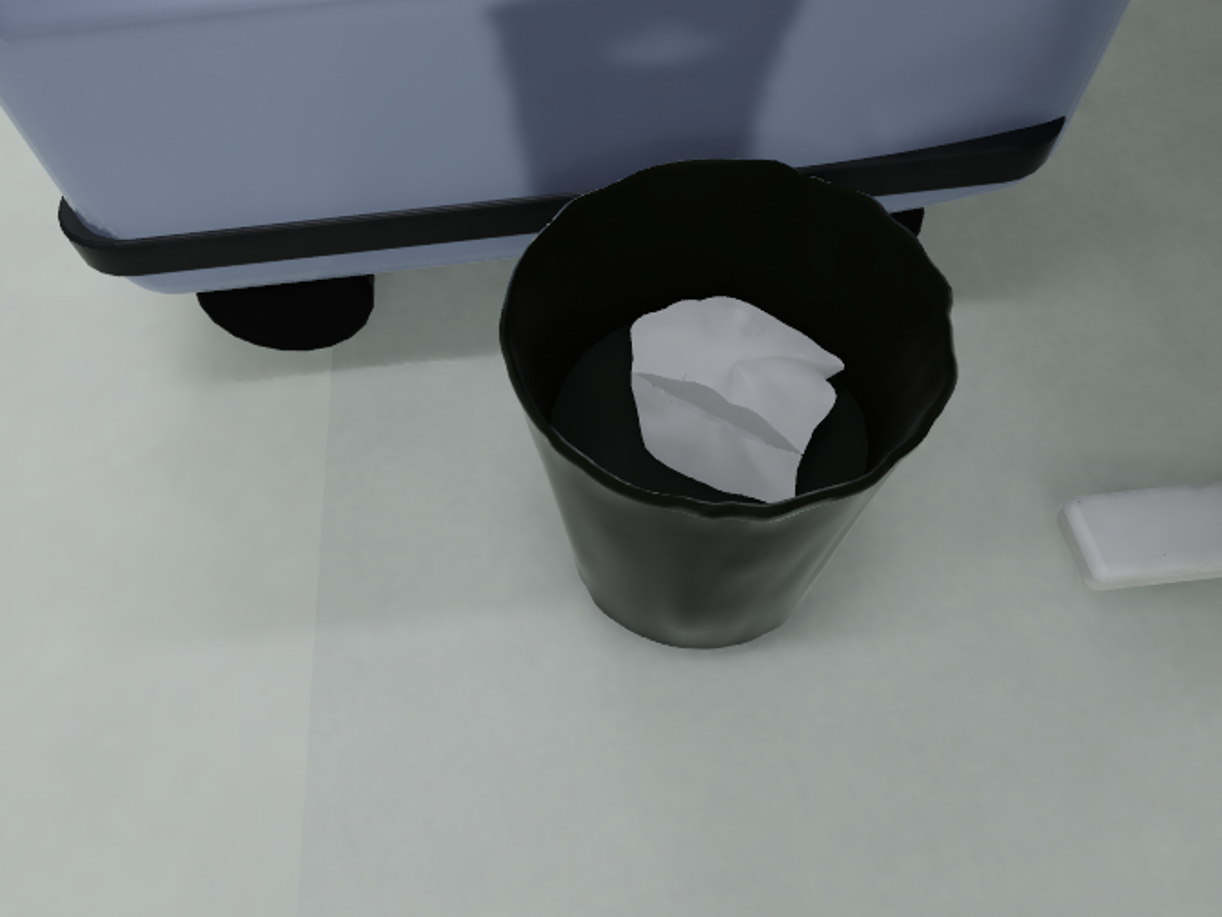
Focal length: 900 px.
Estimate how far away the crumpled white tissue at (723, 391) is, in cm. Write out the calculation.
Real span ~ 12.5 cm
Endpoints: (632, 353), (813, 430)
Apparent span = sqrt((813 - 632)**2 + (430 - 353)**2) = 197 px
Distance from the camera = focal length * real span / apparent span = 900 * 12.5 / 197 = 57.1 cm
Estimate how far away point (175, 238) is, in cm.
63.8
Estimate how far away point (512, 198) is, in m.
0.639
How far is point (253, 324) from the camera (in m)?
0.801
